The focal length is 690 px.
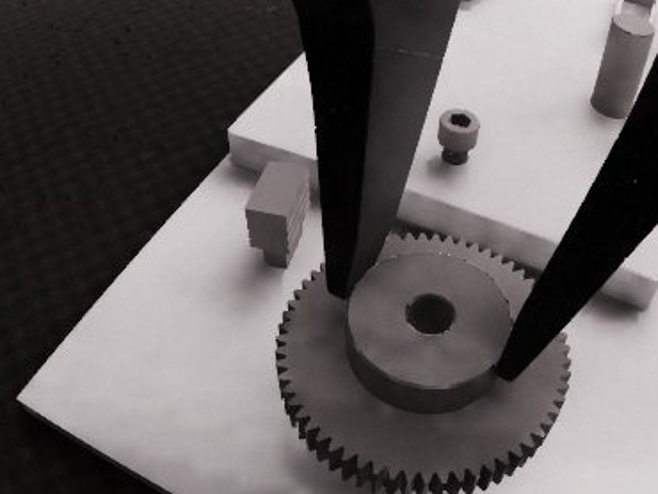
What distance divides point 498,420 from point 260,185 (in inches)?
3.93

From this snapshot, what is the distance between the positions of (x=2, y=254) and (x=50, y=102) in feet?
0.298

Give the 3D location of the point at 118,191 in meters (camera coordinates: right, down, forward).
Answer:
(-0.077, -0.021, 0.246)

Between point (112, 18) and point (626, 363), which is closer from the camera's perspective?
point (626, 363)

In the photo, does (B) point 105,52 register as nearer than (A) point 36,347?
No

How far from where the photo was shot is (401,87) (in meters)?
0.129

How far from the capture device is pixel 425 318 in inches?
5.66

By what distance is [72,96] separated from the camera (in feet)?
0.948

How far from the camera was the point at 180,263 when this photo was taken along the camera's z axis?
21.2 cm

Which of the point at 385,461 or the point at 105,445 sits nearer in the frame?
the point at 385,461

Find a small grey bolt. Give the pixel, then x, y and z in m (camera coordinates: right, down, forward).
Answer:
(456, 134), at (0.039, -0.035, 0.209)

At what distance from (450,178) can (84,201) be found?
13.1 cm

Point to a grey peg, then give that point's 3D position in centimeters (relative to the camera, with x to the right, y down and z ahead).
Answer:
(610, 87), at (10.1, -5.8, 23.2)

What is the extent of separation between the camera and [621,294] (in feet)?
0.648

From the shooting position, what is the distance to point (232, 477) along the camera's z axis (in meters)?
0.165

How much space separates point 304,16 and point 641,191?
64 millimetres

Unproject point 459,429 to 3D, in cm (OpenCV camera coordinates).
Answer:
(2.5, 3.5, 12.9)

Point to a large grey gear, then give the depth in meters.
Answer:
(434, 409), 0.130 meters

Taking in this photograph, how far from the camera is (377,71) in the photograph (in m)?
0.118

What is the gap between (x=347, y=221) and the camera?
5.11 inches

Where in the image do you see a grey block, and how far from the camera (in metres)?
(290, 207), 0.192 metres
